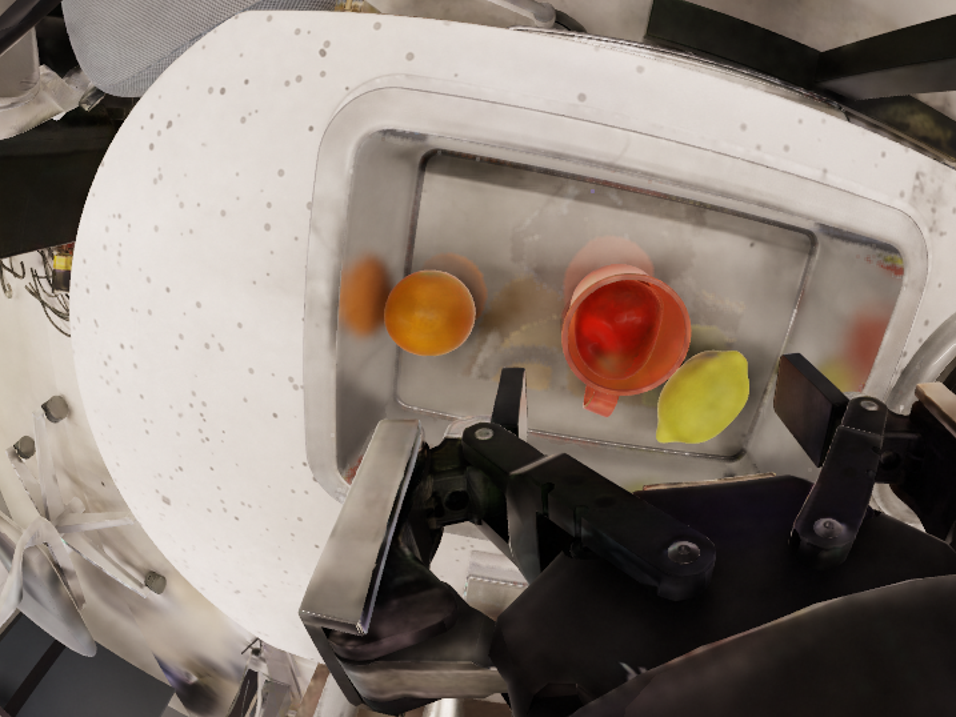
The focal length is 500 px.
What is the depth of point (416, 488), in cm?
9.6
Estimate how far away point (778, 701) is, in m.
0.03
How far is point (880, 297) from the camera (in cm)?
18.9
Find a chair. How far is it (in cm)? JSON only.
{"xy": [62, 589], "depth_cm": 59.7}
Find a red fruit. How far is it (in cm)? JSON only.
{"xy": [606, 344], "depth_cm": 20.8}
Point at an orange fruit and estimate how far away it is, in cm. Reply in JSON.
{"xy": [444, 321], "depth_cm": 21.9}
